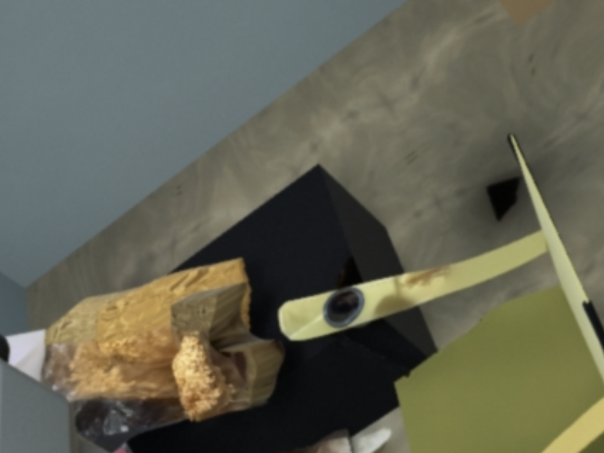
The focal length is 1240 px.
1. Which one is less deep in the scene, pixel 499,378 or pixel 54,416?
pixel 54,416
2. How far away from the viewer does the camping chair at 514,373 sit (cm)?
251
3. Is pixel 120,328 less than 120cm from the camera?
No.
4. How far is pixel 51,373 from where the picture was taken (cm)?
273
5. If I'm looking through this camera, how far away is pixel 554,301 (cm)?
249
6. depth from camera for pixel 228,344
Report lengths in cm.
259
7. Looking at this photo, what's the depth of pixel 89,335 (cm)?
277
